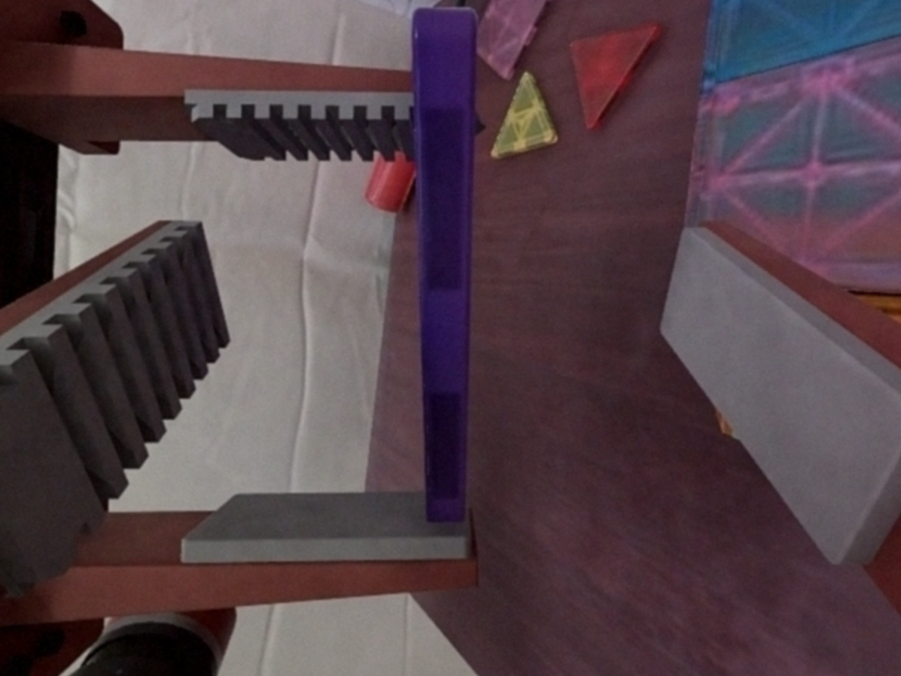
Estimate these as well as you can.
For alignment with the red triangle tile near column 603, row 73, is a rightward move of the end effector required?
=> yes
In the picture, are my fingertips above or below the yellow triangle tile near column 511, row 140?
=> In the picture, the fingertips are below the yellow triangle tile near column 511, row 140.
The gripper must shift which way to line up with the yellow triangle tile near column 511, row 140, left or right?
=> Horizontally, the yellow triangle tile near column 511, row 140 is offset from the gripper to the right.
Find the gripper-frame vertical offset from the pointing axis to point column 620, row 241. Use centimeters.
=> The gripper's vertical error to point column 620, row 241, expressed in its own frame, is 8.3 centimeters down.
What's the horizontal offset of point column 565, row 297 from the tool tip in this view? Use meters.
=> Centering the tool tip on point column 565, row 297 calls for a sideways translation of 0.082 meters to the right.
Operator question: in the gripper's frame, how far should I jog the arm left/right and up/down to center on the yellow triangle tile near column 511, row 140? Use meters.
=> In the gripper's frame, pointing the fingers straight at the yellow triangle tile near column 511, row 140 calls for a shift of 0.053 meters to the right and 0.041 meters down.
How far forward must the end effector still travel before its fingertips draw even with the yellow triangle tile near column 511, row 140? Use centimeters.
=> Ignoring sideways offset, the yellow triangle tile near column 511, row 140 is ahead of the fingertips along the approach axis by 34.1 centimeters.
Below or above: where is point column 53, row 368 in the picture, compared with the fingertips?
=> In the picture, point column 53, row 368 is below the fingertips.
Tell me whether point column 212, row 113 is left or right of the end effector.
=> Compared with the jaws, point column 212, row 113 is off to the left.
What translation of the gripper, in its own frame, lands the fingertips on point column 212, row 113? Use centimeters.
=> Measured from the fingertips in the gripper's own frame, point column 212, row 113 lies 3.3 centimeters to the left, 2.4 centimeters up and 0.8 centimeters forward.
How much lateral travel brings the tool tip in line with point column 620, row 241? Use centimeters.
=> The lateral offset of point column 620, row 241 from the gripper fingertips is 11.0 centimeters to the right.
